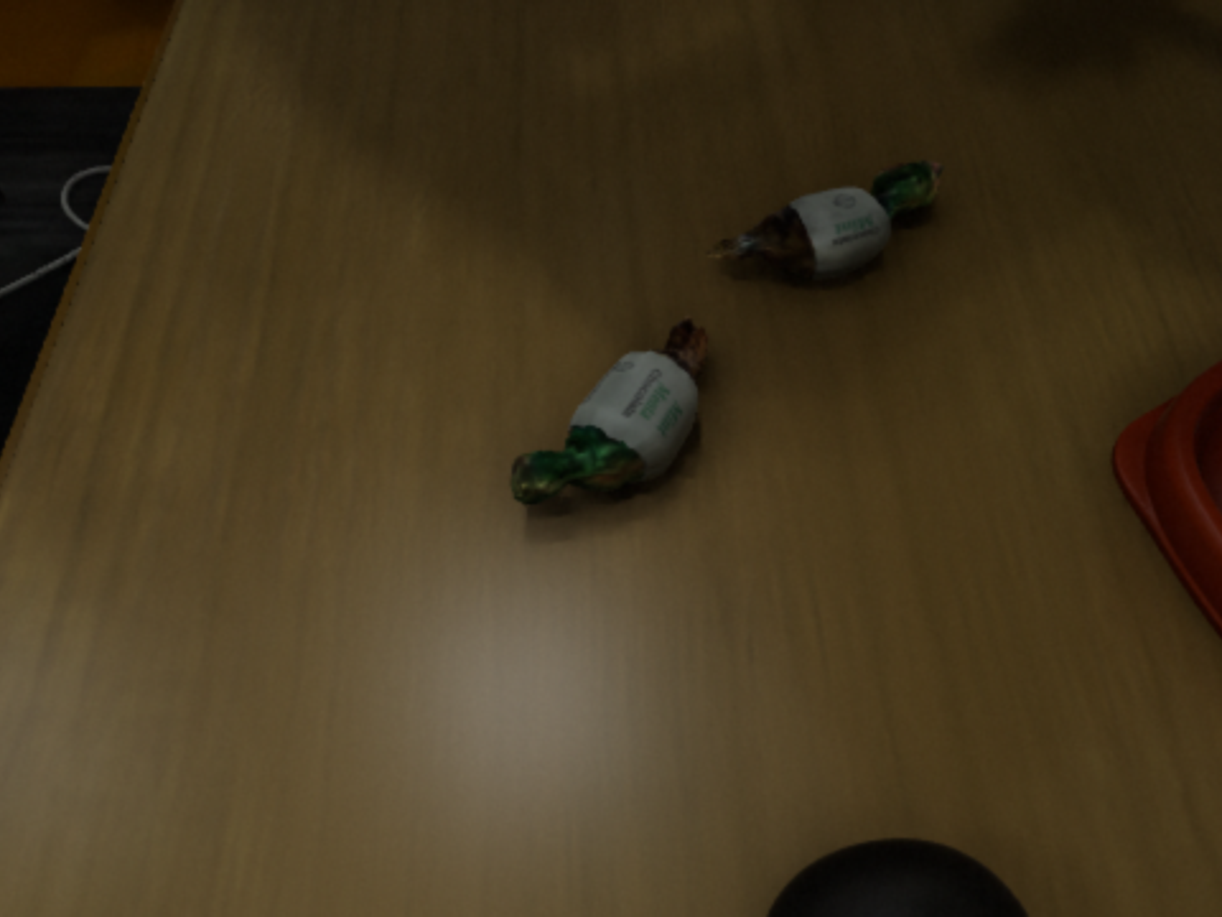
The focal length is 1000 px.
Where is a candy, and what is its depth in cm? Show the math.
Position in the image: (843, 233)
Edge pixels: (819, 193), (847, 272)
Apparent span = sqrt((847 - 819)^2 + (272 - 193)^2) = 84 px
True span: about 1.9 cm
Distance = focal length * true span / apparent span = 1000 * 1.9 / 84 = 22.6 cm
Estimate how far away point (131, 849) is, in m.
0.16
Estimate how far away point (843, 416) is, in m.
0.21
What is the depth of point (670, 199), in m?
0.25
